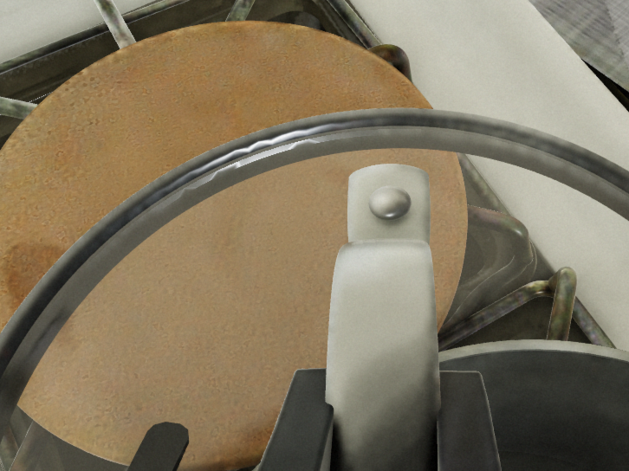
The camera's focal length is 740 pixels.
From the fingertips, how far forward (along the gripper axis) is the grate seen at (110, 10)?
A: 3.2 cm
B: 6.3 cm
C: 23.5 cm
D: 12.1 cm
C: 23.5 cm
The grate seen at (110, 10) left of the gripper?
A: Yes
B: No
A: Yes
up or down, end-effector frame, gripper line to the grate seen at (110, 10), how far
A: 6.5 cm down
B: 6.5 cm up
B: 6.5 cm up
